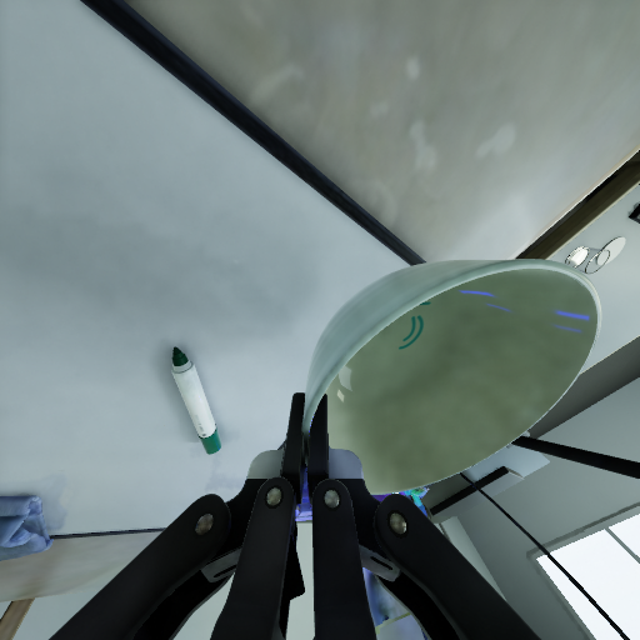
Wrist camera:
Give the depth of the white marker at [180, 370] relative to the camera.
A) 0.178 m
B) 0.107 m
A
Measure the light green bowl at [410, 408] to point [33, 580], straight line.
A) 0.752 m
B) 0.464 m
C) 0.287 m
A
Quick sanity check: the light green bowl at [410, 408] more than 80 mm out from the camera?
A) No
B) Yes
B
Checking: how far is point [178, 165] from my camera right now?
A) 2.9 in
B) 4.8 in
B
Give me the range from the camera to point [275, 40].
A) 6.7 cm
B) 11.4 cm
B
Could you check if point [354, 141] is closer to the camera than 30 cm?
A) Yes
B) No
A
